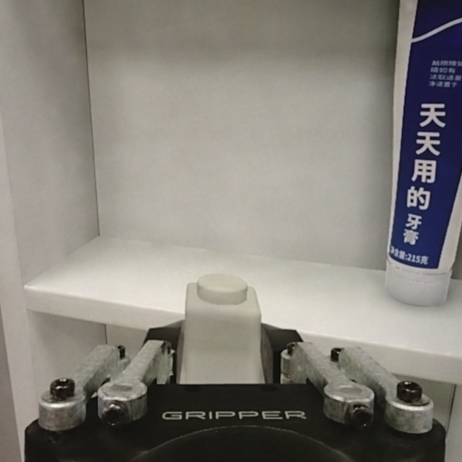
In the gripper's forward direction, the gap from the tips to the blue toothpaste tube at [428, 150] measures 4 centimetres.
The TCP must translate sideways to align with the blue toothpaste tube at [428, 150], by 11 centimetres right.
